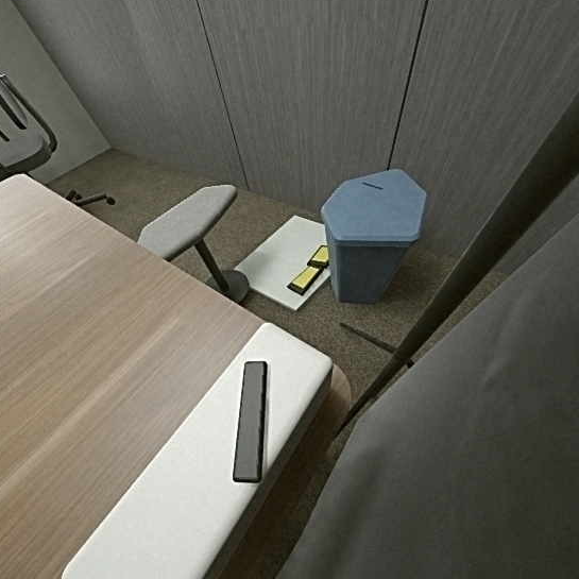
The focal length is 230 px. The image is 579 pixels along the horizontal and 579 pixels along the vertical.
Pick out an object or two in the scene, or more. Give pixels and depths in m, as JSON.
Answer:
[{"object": "blue bin", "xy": [365, 216], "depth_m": 0.762}, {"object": "white board", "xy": [293, 264], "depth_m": 1.211}, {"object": "white box", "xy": [256, 419], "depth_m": 0.098}]

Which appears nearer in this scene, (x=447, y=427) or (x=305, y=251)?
(x=447, y=427)

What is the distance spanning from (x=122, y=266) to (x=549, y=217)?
1.249 metres

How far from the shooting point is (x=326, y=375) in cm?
11.3

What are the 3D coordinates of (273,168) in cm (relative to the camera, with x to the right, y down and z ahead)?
(-10.4, -68.9, 143.5)

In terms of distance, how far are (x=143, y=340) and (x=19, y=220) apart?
0.353m

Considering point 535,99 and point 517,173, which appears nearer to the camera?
point 535,99

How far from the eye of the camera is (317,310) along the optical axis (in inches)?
41.88

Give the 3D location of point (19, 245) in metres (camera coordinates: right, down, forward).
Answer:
(-0.367, -0.055, 0.308)

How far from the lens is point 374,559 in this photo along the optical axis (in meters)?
0.108

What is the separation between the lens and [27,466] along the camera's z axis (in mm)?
145

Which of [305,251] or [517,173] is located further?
[305,251]

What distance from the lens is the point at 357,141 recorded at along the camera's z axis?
1.062 meters

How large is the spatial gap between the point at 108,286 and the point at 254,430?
0.239 m

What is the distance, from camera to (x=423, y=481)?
105 millimetres

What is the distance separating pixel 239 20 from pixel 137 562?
1490mm

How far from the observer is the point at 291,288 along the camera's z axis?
3.568ft

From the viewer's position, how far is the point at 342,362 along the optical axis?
0.907 m
